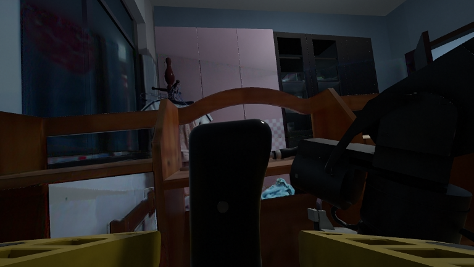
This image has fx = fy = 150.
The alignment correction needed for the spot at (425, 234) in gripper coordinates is 0.137 metres right and 0.021 metres down.
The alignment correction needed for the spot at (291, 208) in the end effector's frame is 0.131 metres right and 0.099 metres down.
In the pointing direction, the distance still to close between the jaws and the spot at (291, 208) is 0.305 metres.
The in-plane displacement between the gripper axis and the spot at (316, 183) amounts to 0.091 metres right and 0.001 metres up.
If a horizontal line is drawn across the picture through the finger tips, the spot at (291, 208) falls above it.
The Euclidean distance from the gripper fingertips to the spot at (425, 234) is 0.147 metres.
